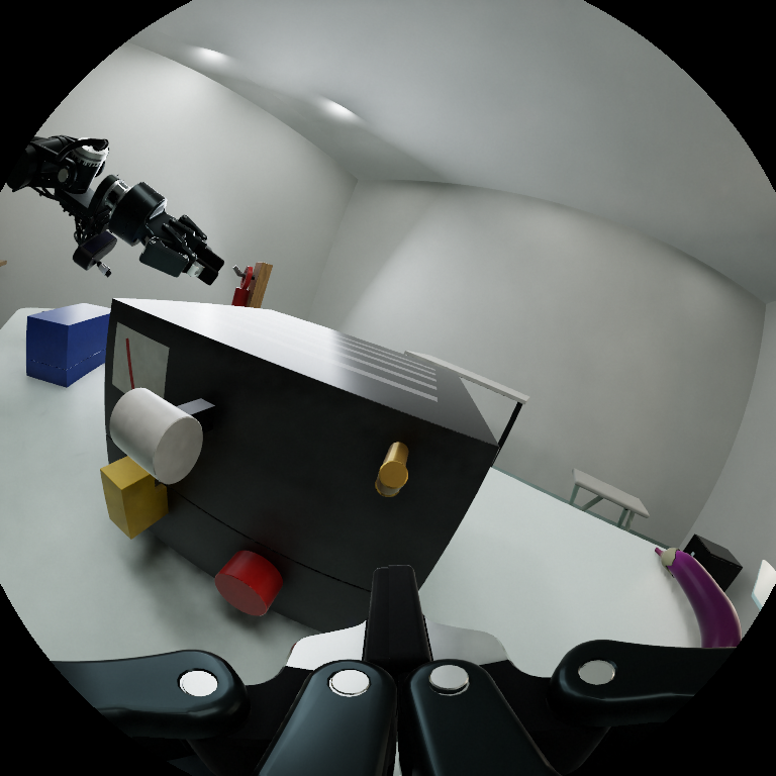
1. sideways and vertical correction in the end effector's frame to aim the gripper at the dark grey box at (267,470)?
4.4 cm left, 3.1 cm up
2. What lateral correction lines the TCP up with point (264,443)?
4.4 cm left
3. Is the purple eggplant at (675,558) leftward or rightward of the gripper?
right
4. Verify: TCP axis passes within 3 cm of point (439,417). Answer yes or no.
no
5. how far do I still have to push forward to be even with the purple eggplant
15.1 cm
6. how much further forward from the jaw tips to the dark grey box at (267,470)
2.7 cm
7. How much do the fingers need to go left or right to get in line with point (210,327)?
7.4 cm left
